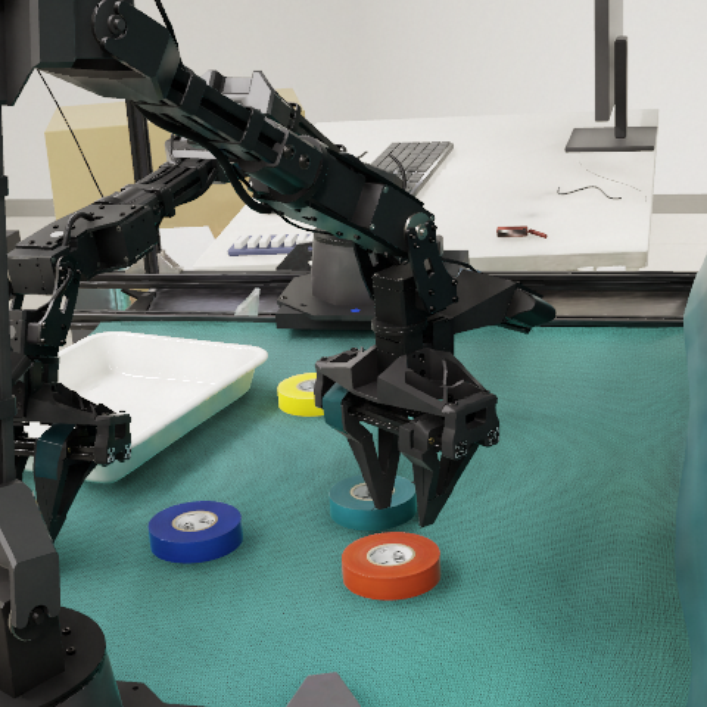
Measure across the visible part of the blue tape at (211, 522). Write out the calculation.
Actual size ~ 7.4 cm
Edge pixels: (149, 537), (241, 527)
Size in pixels = sqrt((241 - 149)**2 + (537 - 527)**2) = 93 px
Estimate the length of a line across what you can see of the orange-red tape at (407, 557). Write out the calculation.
Actual size ~ 7.3 cm
Edge pixels: (341, 566), (440, 566)
Size in pixels = 440 - 341 = 99 px
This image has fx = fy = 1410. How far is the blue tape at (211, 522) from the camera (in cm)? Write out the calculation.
Distance from the camera = focal length * actual size / size in pixels = 1410 * 7.4 / 93 = 112.2 cm
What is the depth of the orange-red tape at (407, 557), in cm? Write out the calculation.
Distance from the camera = focal length * actual size / size in pixels = 1410 * 7.3 / 99 = 104.0 cm
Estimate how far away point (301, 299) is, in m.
1.64
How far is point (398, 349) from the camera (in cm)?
97.6
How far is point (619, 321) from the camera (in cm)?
155.1
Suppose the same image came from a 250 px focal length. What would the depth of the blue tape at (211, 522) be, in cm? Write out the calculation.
Distance from the camera = focal length * actual size / size in pixels = 250 * 7.4 / 93 = 19.9 cm
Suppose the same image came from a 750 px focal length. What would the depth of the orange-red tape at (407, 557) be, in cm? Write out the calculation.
Distance from the camera = focal length * actual size / size in pixels = 750 * 7.3 / 99 = 55.3 cm
